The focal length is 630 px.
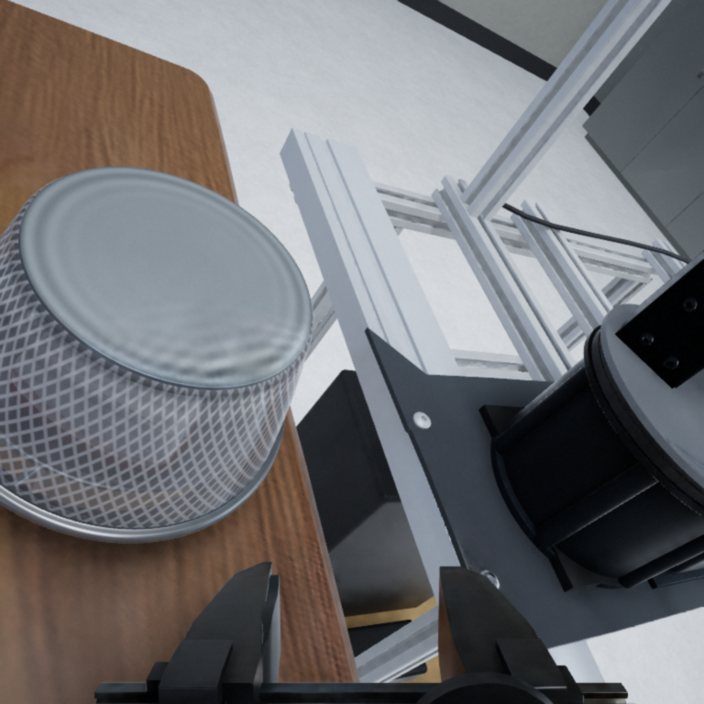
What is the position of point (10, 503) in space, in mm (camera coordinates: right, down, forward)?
(-88, 39, 162)

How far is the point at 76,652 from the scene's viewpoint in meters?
0.18

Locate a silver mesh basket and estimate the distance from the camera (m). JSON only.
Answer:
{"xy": [139, 303], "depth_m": 0.156}

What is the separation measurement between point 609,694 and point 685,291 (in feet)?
0.48

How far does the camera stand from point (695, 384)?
0.25m

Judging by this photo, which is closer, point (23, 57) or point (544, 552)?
point (544, 552)

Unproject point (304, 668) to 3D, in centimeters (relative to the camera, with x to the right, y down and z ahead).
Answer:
(-1.6, 10.4, 20.7)

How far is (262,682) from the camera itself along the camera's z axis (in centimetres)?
12.6

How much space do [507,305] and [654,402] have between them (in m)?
0.19

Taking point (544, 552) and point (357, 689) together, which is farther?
point (544, 552)

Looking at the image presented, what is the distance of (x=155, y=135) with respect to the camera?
357 mm

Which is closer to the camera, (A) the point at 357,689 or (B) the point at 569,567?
(A) the point at 357,689

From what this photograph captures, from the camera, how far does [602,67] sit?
1.209ft

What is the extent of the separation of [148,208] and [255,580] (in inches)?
4.16

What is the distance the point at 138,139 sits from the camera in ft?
1.13

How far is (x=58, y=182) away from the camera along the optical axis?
0.17 meters

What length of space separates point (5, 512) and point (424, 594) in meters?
0.65

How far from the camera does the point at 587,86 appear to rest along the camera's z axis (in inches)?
14.83
